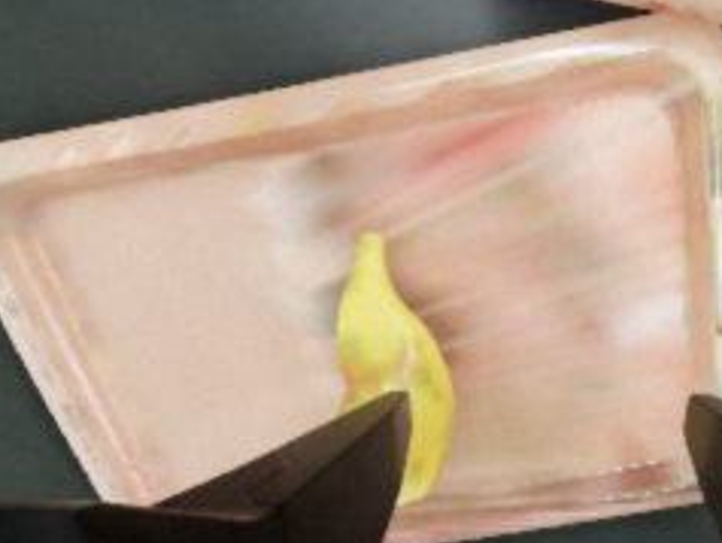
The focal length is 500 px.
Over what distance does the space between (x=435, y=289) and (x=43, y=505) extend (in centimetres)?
12.7

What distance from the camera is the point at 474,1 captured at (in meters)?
0.144

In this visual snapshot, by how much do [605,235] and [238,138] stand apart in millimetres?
105

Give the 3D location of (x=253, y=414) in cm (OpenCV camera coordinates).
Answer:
(-3.1, 5.2, 18.6)

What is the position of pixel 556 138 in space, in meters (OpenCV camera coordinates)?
(0.058, -0.037, 0.141)

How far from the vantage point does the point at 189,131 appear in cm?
16.3

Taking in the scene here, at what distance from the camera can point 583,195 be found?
140 millimetres

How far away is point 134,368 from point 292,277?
6.4 cm

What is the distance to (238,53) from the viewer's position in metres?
0.167

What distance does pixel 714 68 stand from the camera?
0.117 metres

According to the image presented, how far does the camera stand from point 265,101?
155 mm

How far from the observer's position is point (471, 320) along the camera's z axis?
0.157 meters

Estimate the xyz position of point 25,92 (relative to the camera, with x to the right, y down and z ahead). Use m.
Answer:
(-0.081, -0.043, 0.187)

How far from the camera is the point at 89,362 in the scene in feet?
0.649

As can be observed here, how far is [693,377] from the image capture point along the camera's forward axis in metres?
0.136
